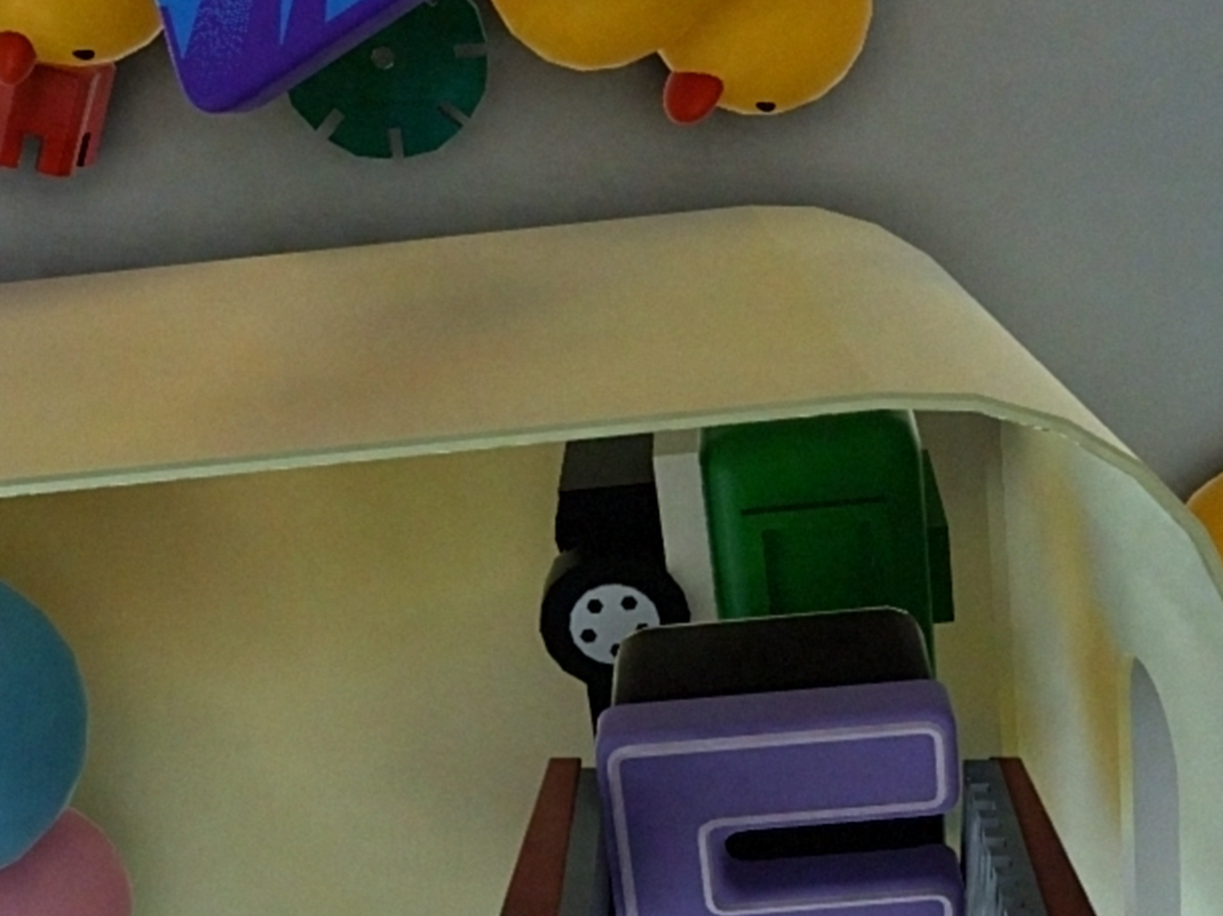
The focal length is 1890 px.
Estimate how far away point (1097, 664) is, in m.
0.246
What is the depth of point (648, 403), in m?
0.184
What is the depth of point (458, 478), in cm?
29.3
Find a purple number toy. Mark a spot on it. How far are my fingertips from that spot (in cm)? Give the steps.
Where the fingertips would meet: at (784, 834), depth ≈ 22.1 cm
Purple number toy: at (742, 790), depth ≈ 21.0 cm
Forward = object depth − fingertip depth = 21.0 − 22.1 = -1.1 cm
Right of the fingertips ≈ -0.5 cm
Down from the fingertips ≈ -0.8 cm
Distance = √(forward² + right² + down²) = √((-1.1)² + (-0.5)² + (-0.8)²) = 1.4 cm
